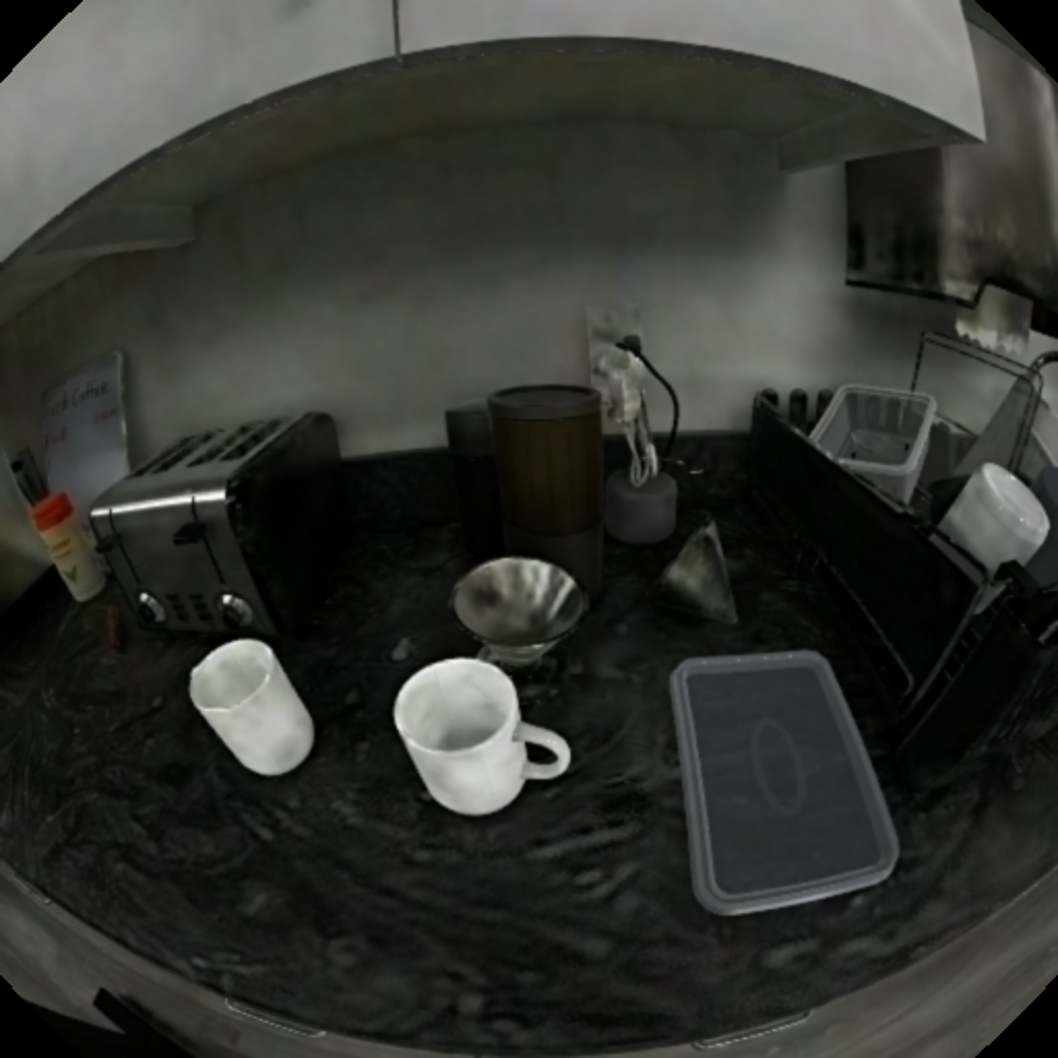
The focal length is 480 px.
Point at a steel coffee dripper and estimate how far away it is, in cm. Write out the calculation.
Location: (503, 592)
Edges: (479, 566), (570, 665)
Apparent span = √((570 - 479)² + (665 - 566)²) = 134 px
Physical span ≈ 11.9 cm
Depth = focal length · physical span / apparent span = 480 · 11.9 / 134 = 42.6 cm
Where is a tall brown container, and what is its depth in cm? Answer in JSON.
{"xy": [527, 459], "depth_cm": 39.2}
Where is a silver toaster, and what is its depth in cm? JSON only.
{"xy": [189, 525], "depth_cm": 36.8}
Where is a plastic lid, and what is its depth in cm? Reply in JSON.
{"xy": [794, 815], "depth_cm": 25.4}
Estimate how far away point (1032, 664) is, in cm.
15.3
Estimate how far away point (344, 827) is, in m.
0.279
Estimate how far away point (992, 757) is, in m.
0.209
